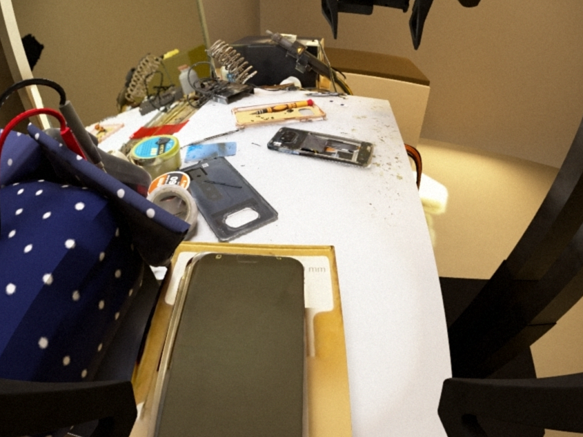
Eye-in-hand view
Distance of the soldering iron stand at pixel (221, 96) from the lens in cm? 60.5 cm
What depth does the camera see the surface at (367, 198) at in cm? 37.7 cm
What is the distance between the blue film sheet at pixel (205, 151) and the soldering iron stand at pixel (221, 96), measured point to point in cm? 22.0 cm
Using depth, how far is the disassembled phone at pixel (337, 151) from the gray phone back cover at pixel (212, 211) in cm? 22.1 cm
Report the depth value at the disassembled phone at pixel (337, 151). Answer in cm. 45.8 cm
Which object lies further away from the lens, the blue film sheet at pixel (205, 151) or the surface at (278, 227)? The blue film sheet at pixel (205, 151)
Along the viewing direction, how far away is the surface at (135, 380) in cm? 14.9 cm
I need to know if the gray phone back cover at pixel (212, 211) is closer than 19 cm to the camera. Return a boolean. False
